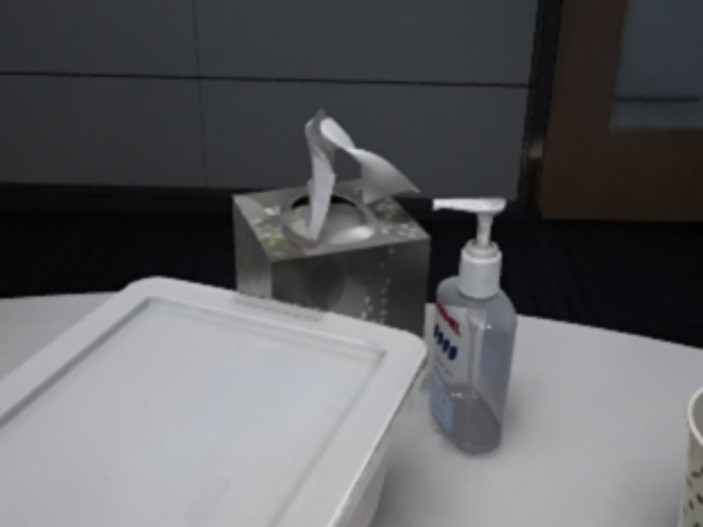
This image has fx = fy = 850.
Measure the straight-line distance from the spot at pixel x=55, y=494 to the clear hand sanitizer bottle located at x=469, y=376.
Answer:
Around 26.3 cm
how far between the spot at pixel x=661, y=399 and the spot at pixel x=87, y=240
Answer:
Around 205.2 cm
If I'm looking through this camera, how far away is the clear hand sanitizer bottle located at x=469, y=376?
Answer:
Around 54.4 cm
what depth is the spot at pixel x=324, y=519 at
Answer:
Around 36.6 cm
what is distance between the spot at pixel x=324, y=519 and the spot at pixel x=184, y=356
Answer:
Around 15.3 cm
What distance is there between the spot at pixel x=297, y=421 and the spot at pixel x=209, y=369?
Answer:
Around 6.8 cm
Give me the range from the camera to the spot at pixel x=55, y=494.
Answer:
Around 38.5 cm
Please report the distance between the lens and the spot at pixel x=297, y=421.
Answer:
Around 43.1 cm
